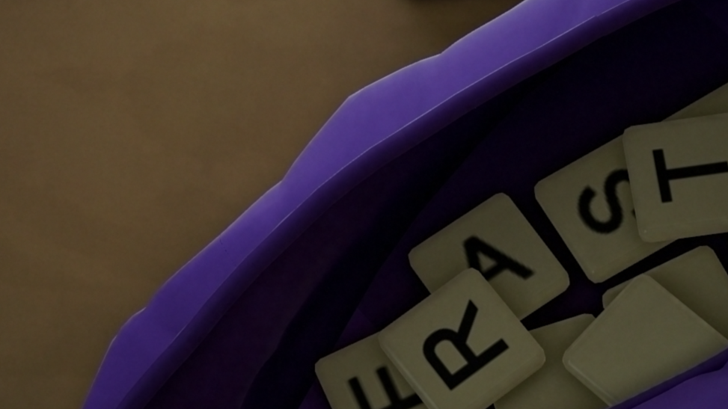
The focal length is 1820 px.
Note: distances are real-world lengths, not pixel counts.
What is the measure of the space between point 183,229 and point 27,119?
0.038 meters

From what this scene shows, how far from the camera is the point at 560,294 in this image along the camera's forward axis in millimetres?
284

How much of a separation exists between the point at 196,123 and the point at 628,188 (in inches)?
3.30

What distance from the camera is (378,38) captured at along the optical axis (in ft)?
1.076

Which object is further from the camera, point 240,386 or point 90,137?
point 90,137

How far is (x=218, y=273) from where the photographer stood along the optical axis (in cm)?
24.9

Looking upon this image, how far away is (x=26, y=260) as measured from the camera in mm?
319

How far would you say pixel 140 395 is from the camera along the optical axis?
0.806 ft

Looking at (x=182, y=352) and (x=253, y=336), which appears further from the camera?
(x=253, y=336)

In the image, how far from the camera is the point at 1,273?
31.9 cm

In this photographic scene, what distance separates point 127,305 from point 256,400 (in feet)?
0.110

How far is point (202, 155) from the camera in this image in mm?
323

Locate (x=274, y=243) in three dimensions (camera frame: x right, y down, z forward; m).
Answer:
(-0.012, 0.005, 0.247)

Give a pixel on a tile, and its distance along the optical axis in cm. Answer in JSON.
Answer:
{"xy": [464, 343], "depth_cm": 27.2}

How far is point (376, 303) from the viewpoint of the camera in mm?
286

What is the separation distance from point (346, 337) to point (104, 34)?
0.281 feet

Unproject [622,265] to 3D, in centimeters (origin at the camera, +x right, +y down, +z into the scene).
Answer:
(4.0, 0.9, 27.9)

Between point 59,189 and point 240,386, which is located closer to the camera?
point 240,386
